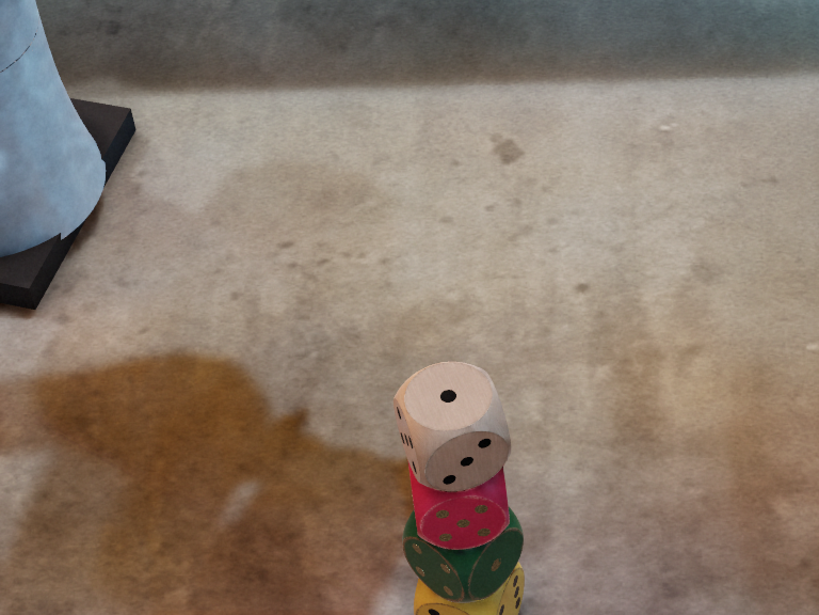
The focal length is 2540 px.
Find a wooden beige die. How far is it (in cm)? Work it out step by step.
Location: (446, 410)
Endpoints: (434, 364), (471, 487)
Span in the image = sqrt((471 - 434)^2 + (487 - 364)^2) = 128 px
Physical span: about 6.7 cm
Depth = focal length * physical span / span in the image = 2540 * 6.7 / 128 = 133.0 cm
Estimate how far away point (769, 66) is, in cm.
173.6
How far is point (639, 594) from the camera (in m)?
1.456
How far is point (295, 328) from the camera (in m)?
1.617
